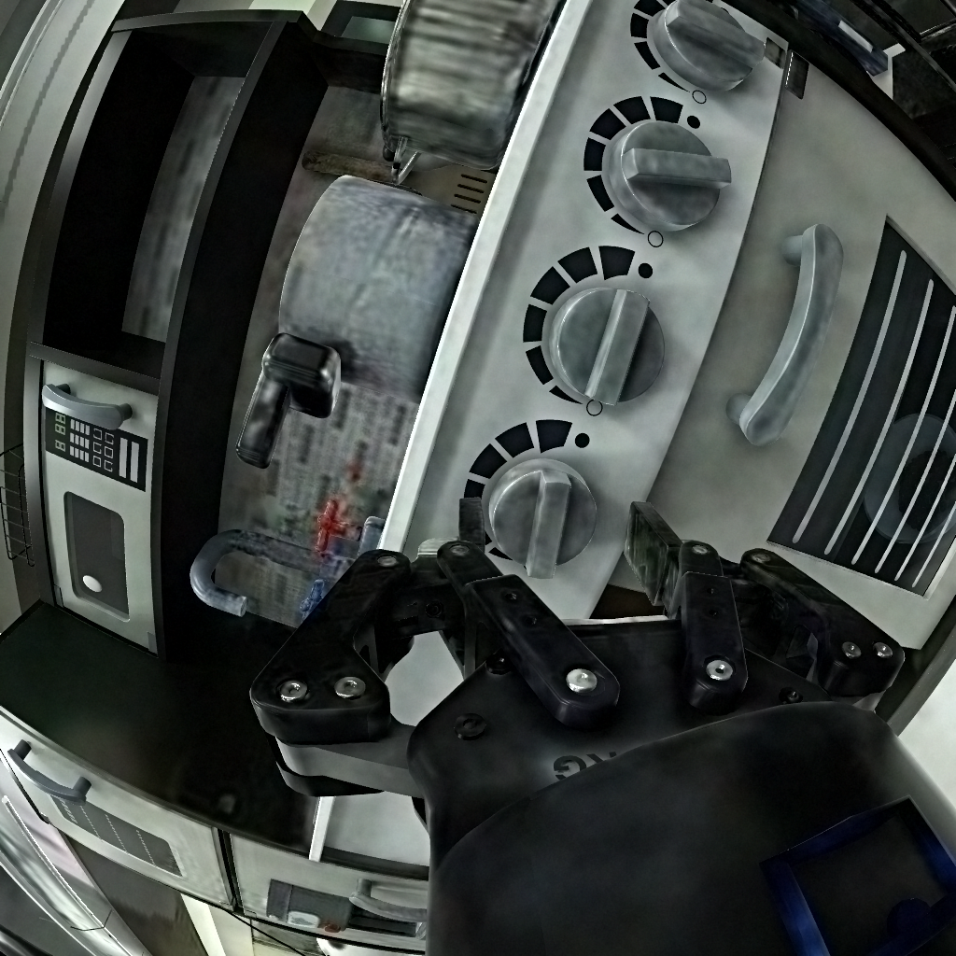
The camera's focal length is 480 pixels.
In which direction and by how much should the end effector translate sideways to align with the grey pot at (393, 319)?
Left by 67 mm.
In which direction and by how much should the end effector translate sideways to align with the spot at (600, 92)?
Right by 20 mm.
In which direction and by how much should the end effector translate sideways to align with the spot at (417, 29)?
Left by 49 mm.
In which direction and by how much should the end effector translate sideways to align with the spot at (357, 504)?
Left by 145 mm.
